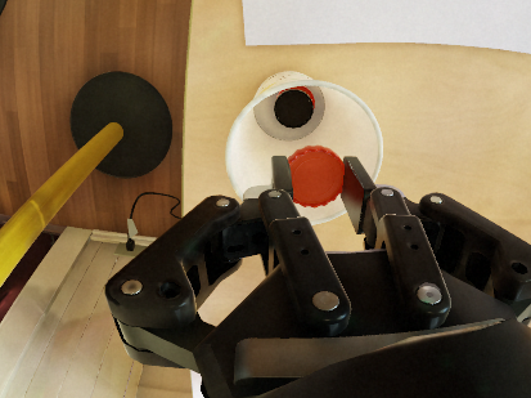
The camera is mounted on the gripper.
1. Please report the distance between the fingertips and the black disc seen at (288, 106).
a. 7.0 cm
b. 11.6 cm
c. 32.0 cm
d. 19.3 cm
b
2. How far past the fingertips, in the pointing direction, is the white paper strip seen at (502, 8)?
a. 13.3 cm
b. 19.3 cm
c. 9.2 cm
a
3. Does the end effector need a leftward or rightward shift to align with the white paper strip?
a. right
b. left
a
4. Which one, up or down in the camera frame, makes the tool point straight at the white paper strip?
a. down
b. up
b
